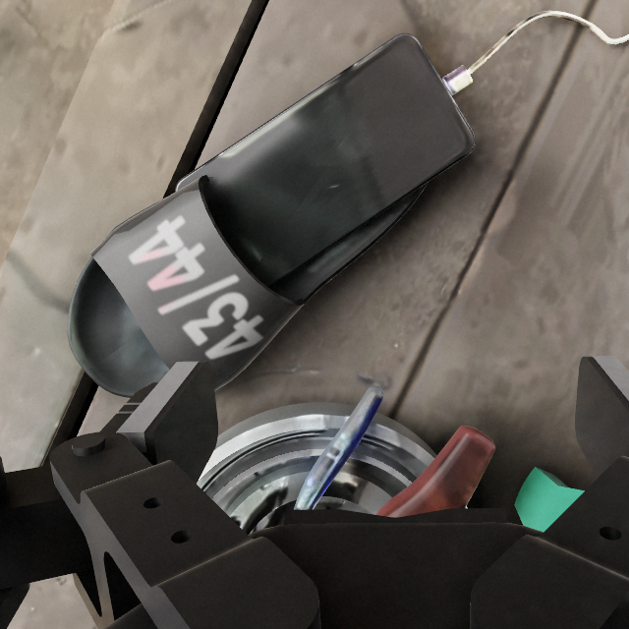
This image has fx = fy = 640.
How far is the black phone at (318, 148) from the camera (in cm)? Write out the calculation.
Real size ≈ 7.1 cm
Edges: (290, 106), (367, 221)
Apparent size = √((367 − 290)² + (221 − 106)²) = 138 px
Depth = focal length × real size ÷ apparent size = 640 × 7.1 ÷ 138 = 32.9 cm
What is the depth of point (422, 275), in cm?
38.2
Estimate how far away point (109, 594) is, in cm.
8.6
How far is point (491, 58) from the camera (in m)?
0.368
